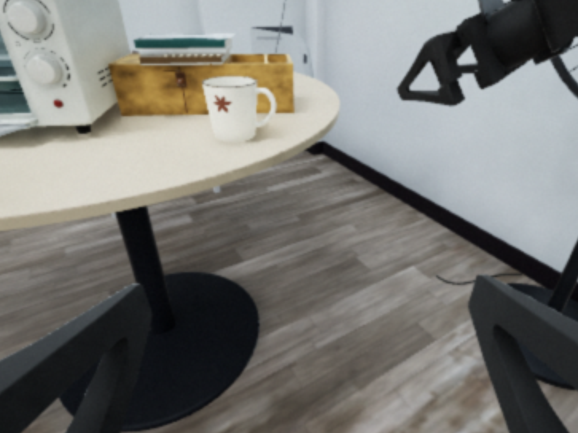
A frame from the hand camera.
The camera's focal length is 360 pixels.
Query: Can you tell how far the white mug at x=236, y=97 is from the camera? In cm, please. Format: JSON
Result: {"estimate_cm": 51.1}
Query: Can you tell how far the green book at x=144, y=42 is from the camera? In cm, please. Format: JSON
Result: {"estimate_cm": 61.9}
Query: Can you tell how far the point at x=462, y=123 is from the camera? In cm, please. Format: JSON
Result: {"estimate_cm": 142.6}
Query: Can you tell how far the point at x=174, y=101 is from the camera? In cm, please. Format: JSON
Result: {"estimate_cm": 66.3}
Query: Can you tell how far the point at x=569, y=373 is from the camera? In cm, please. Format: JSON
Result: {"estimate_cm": 6.9}
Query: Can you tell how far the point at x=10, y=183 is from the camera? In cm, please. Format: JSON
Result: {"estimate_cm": 44.8}
